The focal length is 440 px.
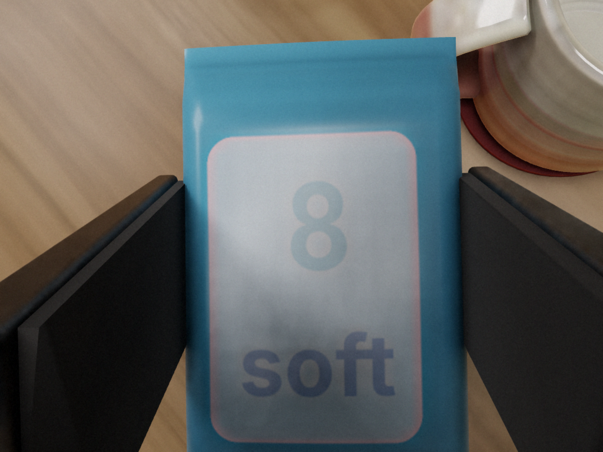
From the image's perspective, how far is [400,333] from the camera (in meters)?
0.079

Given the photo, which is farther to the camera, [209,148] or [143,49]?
[143,49]

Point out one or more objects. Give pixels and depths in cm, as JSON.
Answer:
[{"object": "small blue package", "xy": [365, 202], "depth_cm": 8.0}]

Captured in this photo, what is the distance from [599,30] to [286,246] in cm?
18.1

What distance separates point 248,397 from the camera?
0.261 feet

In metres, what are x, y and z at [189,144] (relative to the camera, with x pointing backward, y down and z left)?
(-0.083, -0.015, 0.021)

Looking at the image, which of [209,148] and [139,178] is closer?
[209,148]

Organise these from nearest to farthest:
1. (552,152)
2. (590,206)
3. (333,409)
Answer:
1. (333,409)
2. (552,152)
3. (590,206)

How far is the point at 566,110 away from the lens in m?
0.134

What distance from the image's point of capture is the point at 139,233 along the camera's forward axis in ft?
0.206

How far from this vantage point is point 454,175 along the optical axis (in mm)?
80

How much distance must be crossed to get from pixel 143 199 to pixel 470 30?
0.356ft

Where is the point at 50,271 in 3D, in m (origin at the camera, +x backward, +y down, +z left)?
(-0.049, 0.005, 0.028)

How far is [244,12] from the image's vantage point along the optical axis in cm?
22.2

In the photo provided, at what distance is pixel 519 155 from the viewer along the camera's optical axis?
0.600 feet

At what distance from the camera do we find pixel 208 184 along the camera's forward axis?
3.21 inches

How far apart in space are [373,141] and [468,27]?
2.97 inches

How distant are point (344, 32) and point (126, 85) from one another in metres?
0.117
